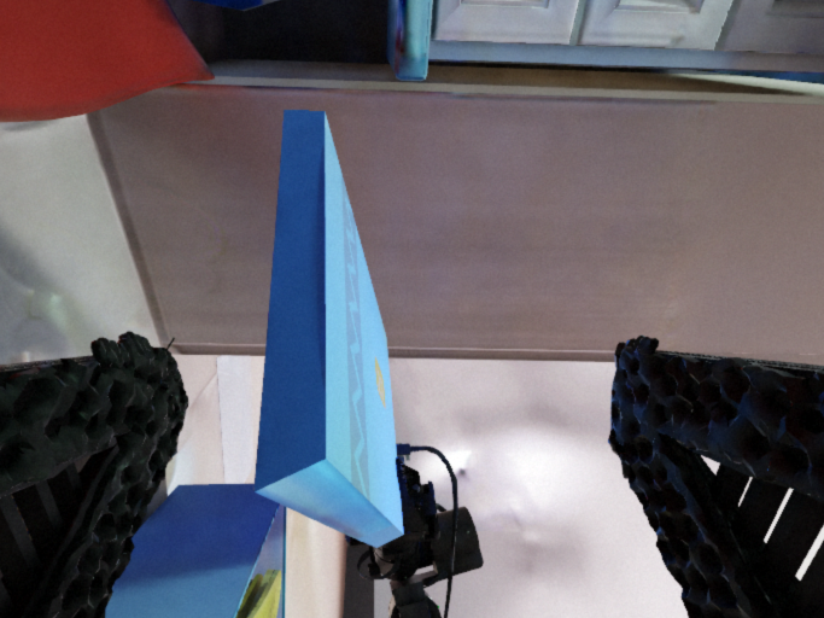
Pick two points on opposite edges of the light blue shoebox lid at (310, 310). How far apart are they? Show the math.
Actual size ≈ 24.8 cm
Edge pixels: (293, 109), (330, 527)
Size in the image = √((330 - 293)² + (527 - 109)²) = 420 px
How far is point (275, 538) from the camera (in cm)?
46.3
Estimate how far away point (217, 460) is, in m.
0.844
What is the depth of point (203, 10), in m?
0.733
